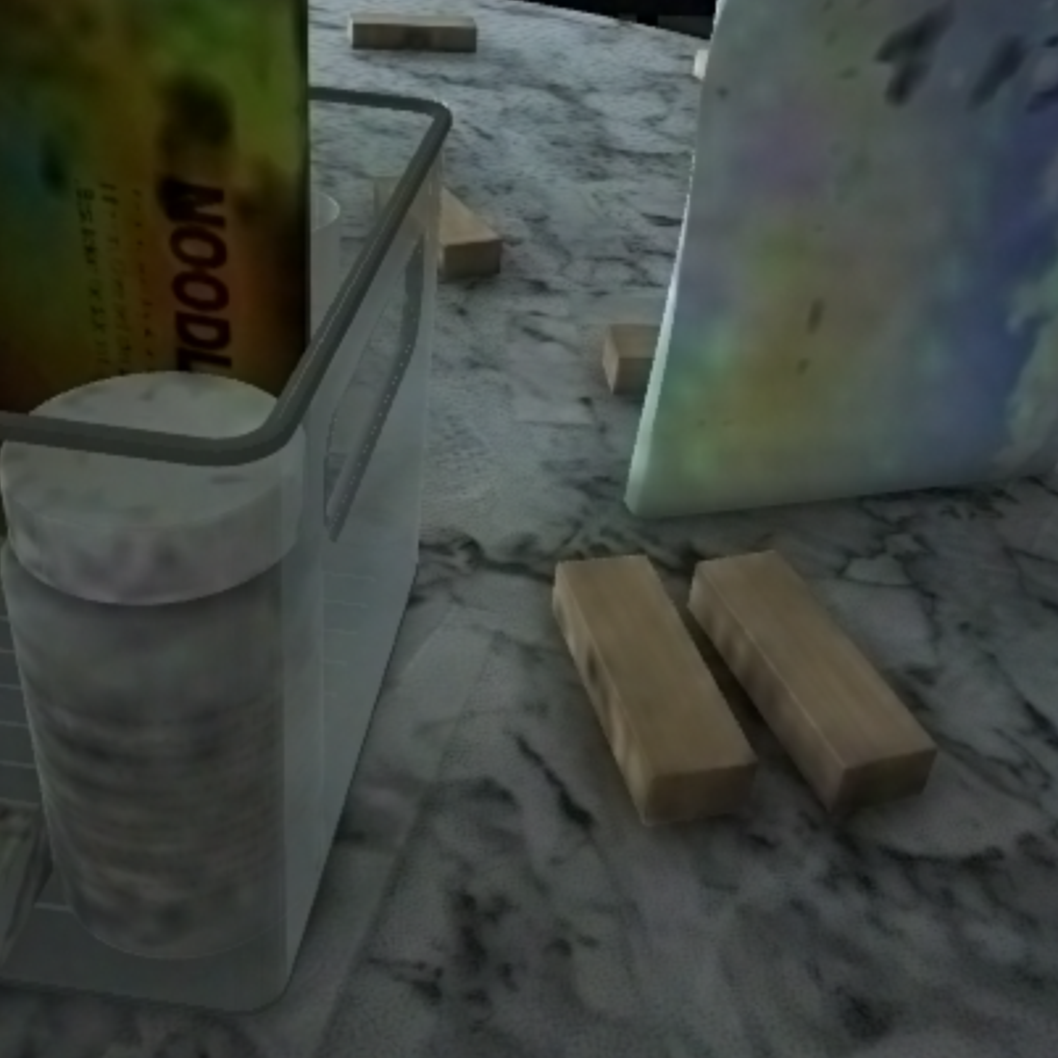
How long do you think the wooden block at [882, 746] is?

roughly 7.6 centimetres

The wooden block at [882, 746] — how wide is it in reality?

roughly 2.8 centimetres

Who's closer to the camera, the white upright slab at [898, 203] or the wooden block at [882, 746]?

the wooden block

